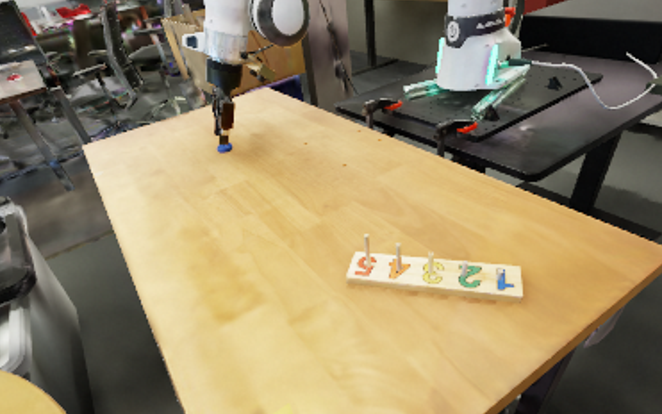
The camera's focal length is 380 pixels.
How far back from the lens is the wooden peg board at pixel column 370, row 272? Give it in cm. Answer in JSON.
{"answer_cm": 49.7}
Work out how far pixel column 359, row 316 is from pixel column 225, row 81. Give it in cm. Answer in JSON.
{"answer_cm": 61.8}
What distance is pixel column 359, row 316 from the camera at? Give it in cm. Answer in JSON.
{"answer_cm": 44.8}
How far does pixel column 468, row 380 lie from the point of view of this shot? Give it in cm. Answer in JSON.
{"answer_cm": 35.8}
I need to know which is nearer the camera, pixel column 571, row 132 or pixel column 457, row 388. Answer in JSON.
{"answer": "pixel column 457, row 388"}
